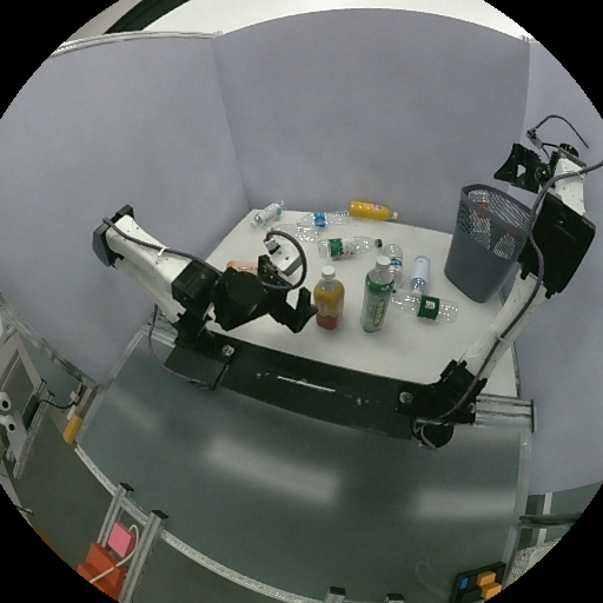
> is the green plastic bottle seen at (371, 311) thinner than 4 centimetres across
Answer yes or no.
No
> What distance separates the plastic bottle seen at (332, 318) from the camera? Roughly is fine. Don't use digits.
Fifty-nine centimetres
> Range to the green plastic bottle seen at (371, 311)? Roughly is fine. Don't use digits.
Fifty-four centimetres
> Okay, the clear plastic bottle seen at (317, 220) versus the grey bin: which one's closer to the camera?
The grey bin
